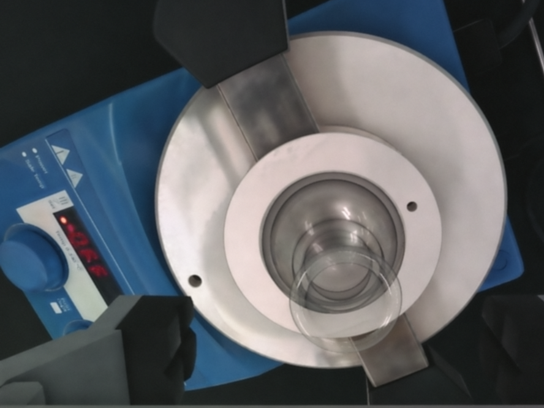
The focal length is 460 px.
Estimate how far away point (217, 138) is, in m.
0.180
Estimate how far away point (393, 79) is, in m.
0.173
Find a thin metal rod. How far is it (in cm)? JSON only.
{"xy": [536, 45], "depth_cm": 25.4}
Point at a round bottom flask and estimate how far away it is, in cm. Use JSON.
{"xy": [353, 246], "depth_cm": 10.8}
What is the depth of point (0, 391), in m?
0.063
